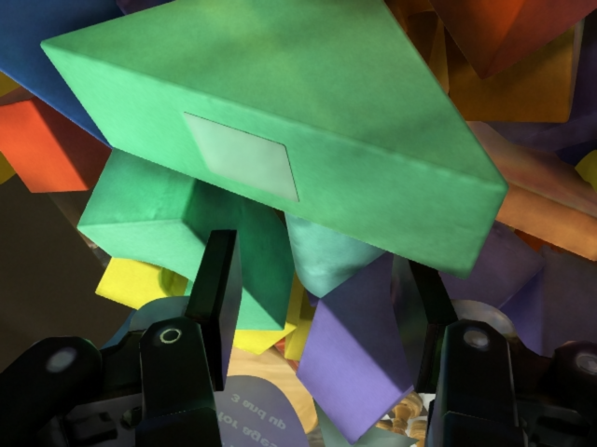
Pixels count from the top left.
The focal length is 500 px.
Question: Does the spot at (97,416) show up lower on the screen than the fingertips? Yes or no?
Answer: yes

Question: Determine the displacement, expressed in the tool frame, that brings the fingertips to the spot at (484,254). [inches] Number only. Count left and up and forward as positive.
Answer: [-2.3, -0.6, +1.0]

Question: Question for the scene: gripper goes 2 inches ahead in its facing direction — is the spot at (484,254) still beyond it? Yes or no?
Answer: no

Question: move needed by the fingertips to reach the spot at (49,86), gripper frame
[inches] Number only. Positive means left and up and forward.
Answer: [+2.7, +1.8, +0.4]

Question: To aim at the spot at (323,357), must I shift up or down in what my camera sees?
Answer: down

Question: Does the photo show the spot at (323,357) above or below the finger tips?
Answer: below

